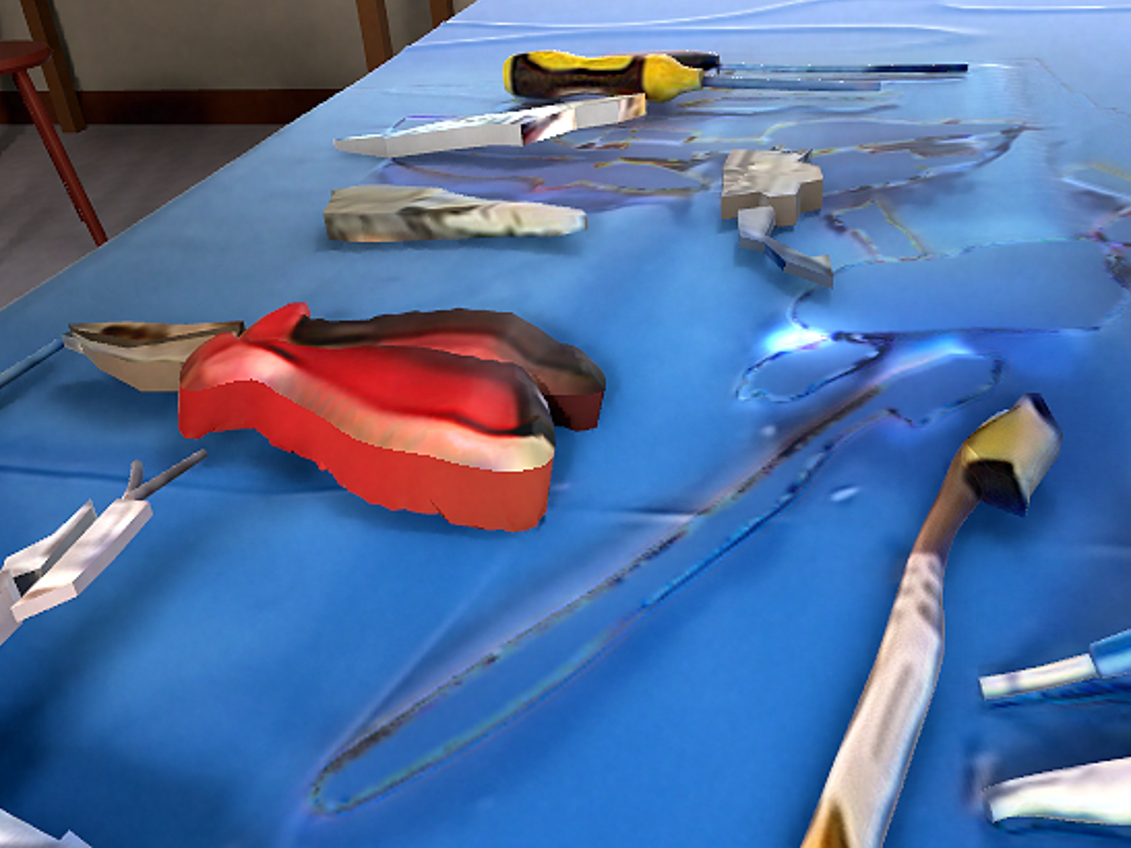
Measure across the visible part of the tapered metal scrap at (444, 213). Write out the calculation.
Actual size ≈ 10.1 cm
Edge pixels: (322, 213), (582, 213)
Size in pixels = 582 - 322 = 260 px
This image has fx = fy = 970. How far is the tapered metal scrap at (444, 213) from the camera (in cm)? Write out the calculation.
Depth = focal length * actual size / size in pixels = 970 * 10.1 / 260 = 37.7 cm
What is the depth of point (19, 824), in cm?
14.0
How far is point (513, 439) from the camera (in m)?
0.225
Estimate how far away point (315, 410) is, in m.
0.237
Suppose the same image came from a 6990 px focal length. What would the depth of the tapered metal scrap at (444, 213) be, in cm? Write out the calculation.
Depth = focal length * actual size / size in pixels = 6990 * 10.1 / 260 = 271.5 cm
